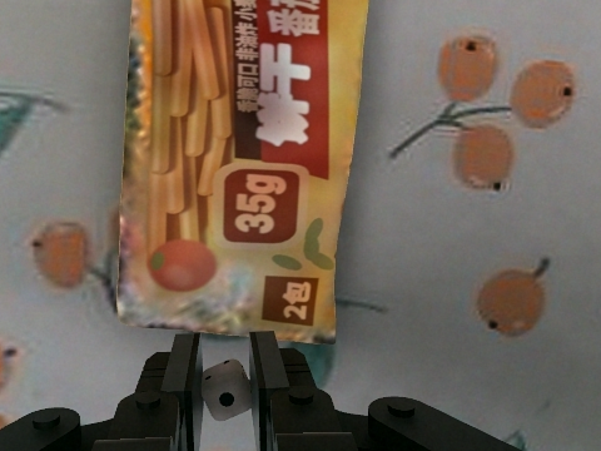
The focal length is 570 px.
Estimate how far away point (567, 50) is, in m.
0.195
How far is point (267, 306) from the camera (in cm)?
18.7
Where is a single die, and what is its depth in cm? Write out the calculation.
Position in the image: (219, 399)
Edges: (215, 365), (237, 415)
Span in pixels = √((237 − 215)² + (415 − 365)²) = 55 px
Actual span ≈ 1.4 cm
Depth = focal length × actual span / span in pixels = 570 × 1.4 / 55 = 14.5 cm
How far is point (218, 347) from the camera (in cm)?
21.3
